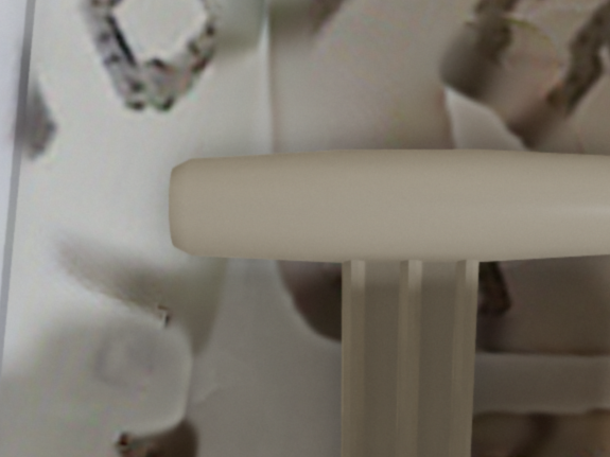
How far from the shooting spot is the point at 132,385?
121 mm

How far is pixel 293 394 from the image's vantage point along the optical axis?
12.1cm

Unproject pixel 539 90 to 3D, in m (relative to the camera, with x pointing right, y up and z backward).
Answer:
(0.028, 0.016, -0.112)

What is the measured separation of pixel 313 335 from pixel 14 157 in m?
0.043

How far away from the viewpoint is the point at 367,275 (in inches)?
4.31

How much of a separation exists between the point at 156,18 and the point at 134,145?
0.015 meters

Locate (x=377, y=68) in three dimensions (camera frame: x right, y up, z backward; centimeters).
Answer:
(0.8, 1.9, -11.1)

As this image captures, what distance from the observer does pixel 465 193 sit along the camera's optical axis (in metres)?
0.102

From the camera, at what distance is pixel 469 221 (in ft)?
0.335

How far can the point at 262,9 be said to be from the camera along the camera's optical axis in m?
0.110

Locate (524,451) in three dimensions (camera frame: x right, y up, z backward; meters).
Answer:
(0.029, -0.029, -0.123)

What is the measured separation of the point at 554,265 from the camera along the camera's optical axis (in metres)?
0.117

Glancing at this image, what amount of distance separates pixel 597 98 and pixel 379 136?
2.6 cm

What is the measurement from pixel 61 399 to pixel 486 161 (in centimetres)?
6.1

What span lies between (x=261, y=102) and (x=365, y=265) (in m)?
0.023

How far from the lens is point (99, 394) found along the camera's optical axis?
0.122 meters

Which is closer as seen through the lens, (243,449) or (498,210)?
(498,210)

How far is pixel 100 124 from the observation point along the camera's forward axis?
113 millimetres

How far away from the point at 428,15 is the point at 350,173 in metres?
0.022
